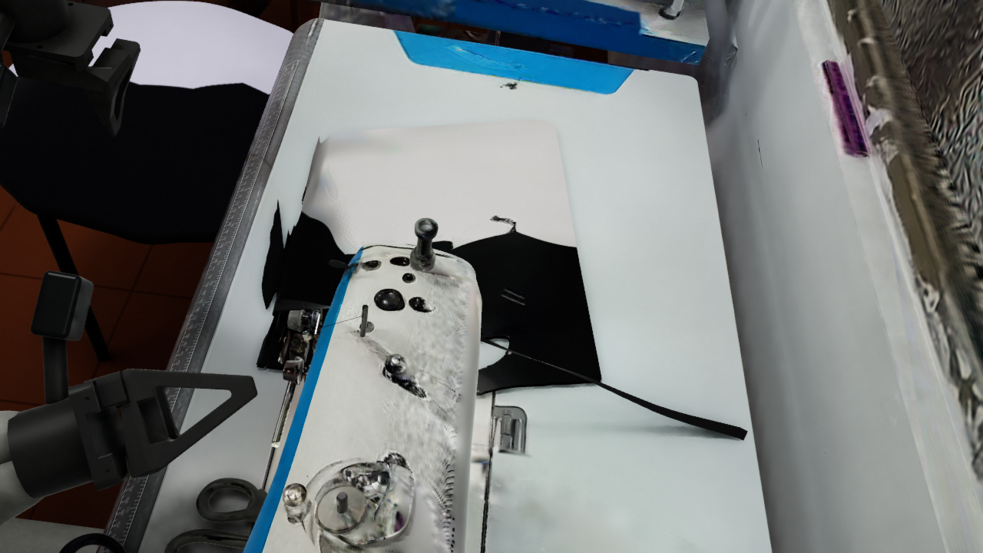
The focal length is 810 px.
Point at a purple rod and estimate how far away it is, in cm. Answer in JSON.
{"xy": [851, 131], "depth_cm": 83.0}
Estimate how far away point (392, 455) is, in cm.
44.1
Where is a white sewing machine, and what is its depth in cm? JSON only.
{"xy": [388, 384], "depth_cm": 46.7}
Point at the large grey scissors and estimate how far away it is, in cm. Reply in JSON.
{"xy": [248, 515], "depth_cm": 61.8}
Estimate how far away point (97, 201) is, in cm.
111.6
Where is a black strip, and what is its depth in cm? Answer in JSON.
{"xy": [719, 428], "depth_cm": 73.3}
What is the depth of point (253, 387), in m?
0.549
